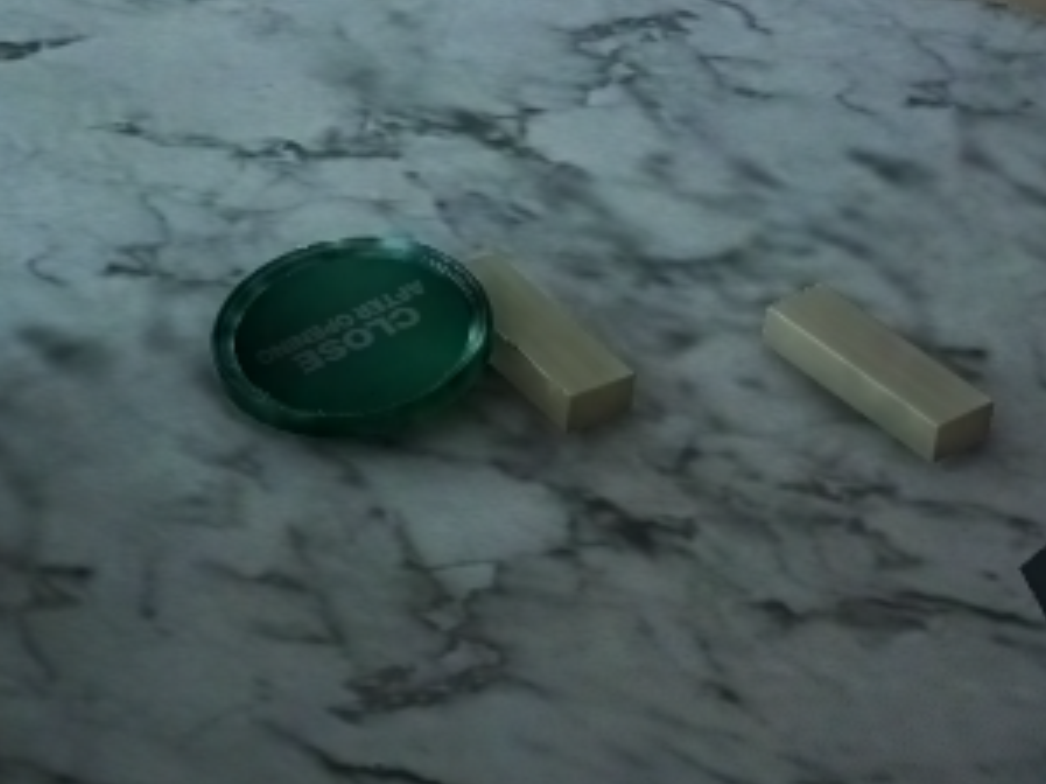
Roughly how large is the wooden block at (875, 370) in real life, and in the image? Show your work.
Real size: about 7.7 cm
Opposite edges: (779, 301), (975, 441)
Size in pixels = sqrt((975 - 779)^2 + (441 - 301)^2) = 241 px
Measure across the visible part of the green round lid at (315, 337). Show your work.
Real size: about 8.7 cm
Opposite edges: (209, 337), (493, 337)
Size in pixels = 493 - 209 = 284 px
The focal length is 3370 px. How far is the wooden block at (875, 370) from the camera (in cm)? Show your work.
Depth = focal length * real size / size in pixels = 3370 * 7.7 / 241 = 107.7 cm
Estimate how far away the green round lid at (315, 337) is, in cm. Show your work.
Depth = focal length * real size / size in pixels = 3370 * 8.7 / 284 = 103.2 cm
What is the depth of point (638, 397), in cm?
103.1
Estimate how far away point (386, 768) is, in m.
0.887
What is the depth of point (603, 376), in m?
1.014
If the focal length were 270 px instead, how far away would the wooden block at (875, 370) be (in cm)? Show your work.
Depth = focal length * real size / size in pixels = 270 * 7.7 / 241 = 8.6 cm
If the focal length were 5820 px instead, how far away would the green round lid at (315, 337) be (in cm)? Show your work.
Depth = focal length * real size / size in pixels = 5820 * 8.7 / 284 = 178.3 cm
